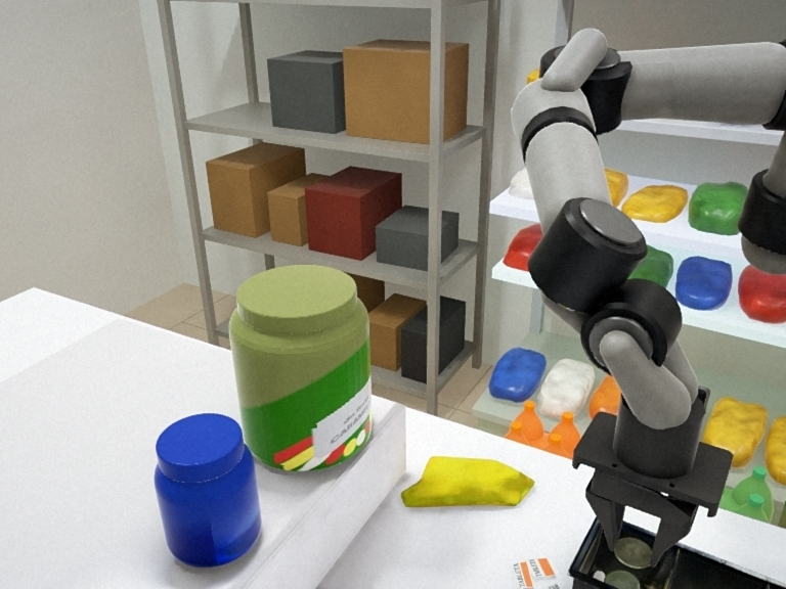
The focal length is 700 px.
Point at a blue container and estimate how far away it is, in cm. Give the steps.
Pixel: (218, 517)
Edge pixels: (194, 414), (219, 565)
Apparent span = sqrt((219 - 194)**2 + (565 - 414)**2) = 153 px
Actual span ~ 10.9 cm
Distance = focal length * actual span / apparent span = 700 * 10.9 / 153 = 49.9 cm
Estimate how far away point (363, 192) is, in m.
2.325
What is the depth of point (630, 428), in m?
0.488
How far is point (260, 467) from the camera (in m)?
0.606
